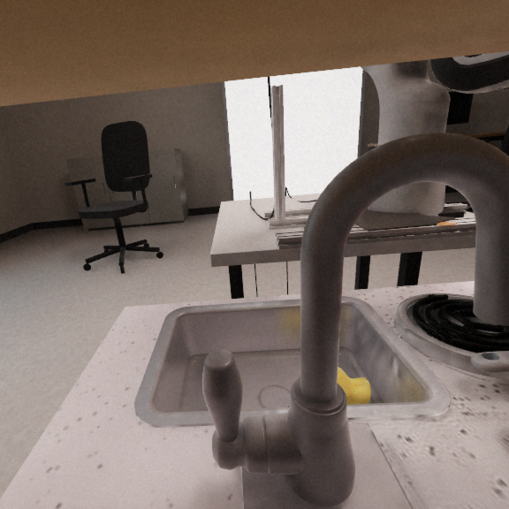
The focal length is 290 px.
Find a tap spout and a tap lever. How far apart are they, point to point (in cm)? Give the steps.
Tap spout: at (502, 232), depth ≈ 11.7 cm
Tap lever: at (227, 375), depth ≈ 14.5 cm
Difference in the image plane ≈ 13.1 cm
Depth difference = 14.5 - 11.7 = 2.8 cm
Total distance = √(difference in the image plane² + depth difference²) = √(13.1² + 2.8²) = 13.4 cm
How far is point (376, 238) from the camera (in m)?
0.481
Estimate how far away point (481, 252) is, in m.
0.127
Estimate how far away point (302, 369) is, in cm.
15.0
